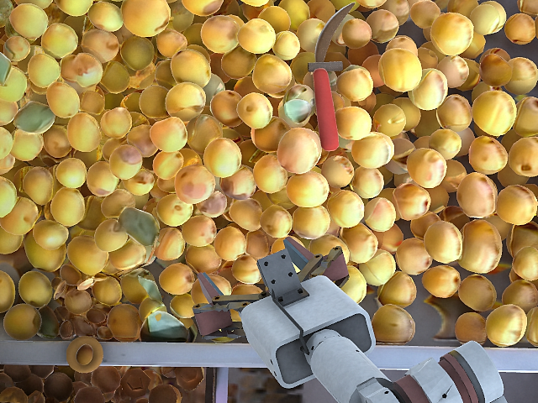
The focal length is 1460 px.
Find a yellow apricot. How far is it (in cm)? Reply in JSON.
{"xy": [23, 326], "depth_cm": 145.4}
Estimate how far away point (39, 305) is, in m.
1.474
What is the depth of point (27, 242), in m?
1.475
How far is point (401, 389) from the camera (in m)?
1.054
